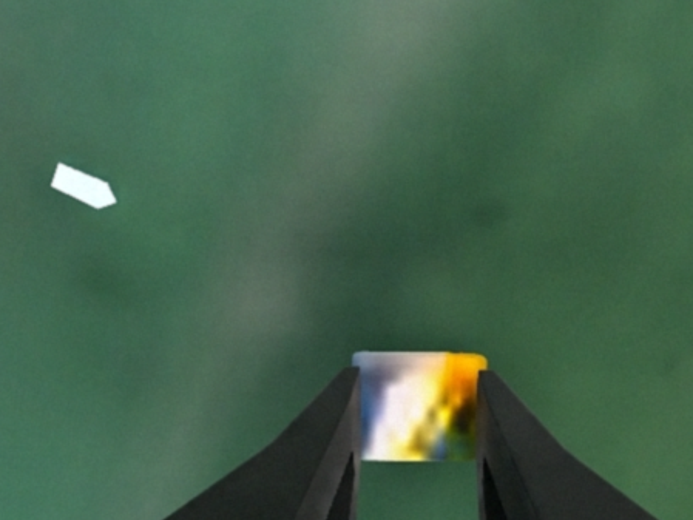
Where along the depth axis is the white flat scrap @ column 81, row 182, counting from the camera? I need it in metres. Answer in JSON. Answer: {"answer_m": 0.135}
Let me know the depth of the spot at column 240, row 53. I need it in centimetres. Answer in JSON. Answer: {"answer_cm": 12.5}
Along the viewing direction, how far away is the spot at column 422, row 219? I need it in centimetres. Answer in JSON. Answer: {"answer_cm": 13.2}
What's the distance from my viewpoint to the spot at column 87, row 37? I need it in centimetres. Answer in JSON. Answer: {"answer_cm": 12.7}
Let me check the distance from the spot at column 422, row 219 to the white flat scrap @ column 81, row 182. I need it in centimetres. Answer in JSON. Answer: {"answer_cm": 6.9}
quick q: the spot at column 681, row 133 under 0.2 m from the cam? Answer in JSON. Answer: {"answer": true}
